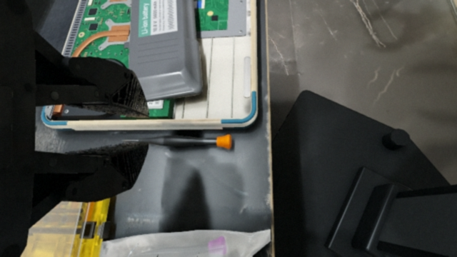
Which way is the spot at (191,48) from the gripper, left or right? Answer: right
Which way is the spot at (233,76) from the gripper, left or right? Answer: right
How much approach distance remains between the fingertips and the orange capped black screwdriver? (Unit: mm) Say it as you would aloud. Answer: thirty-eight millimetres
